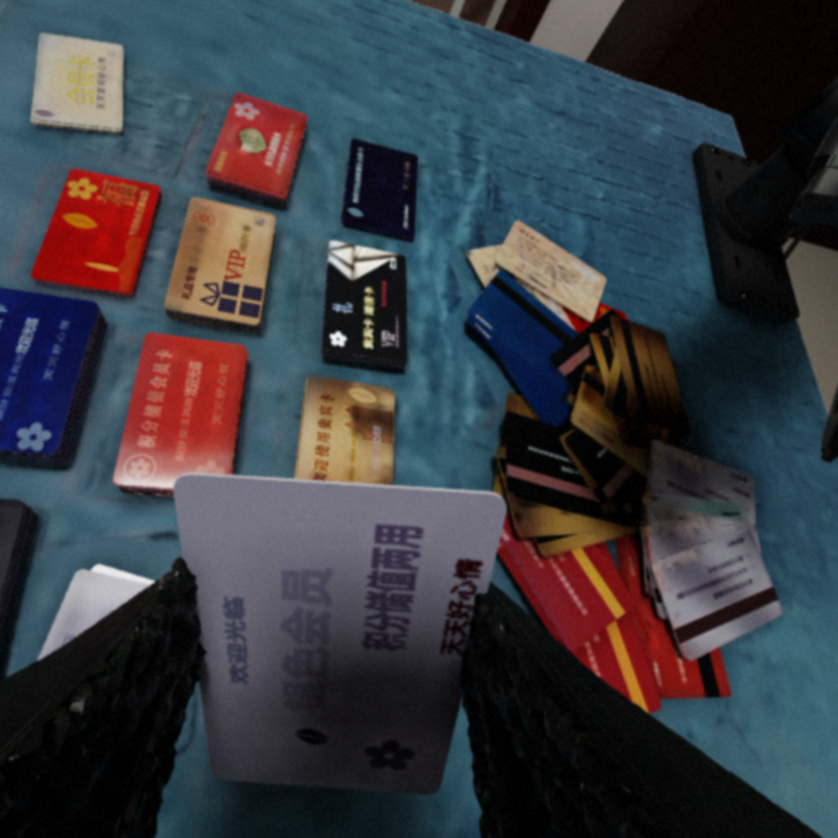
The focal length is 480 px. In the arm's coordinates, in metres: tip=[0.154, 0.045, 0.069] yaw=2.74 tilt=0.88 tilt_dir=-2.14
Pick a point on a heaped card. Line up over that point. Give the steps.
Heaped card: at (691, 683)
Where the gripper would land: (276, 609)
Offset right in the image ≈ 0.235 m
Offset up in the image ≈ -0.026 m
Image right, in the arm's axes = (cos(yaw), sin(yaw)) = (cos(2.74), sin(2.74)) = (-0.920, 0.391)
Image up, in the arm's axes = (-sin(yaw), cos(yaw)) = (-0.391, -0.920)
Move = offset right * image right + offset up * image up = 0.235 * (-0.920, 0.391) + (-0.026) * (-0.391, -0.920) = (-0.206, 0.116) m
Goal = tip + move = (0.154, 0.045) + (-0.206, 0.116) = (-0.052, 0.161) m
Distance to move = sqrt((-0.206)^2 + 0.116^2) = 0.236 m
Lined up before moving (within 0.02 m)? 0.236 >= 0.02, so no
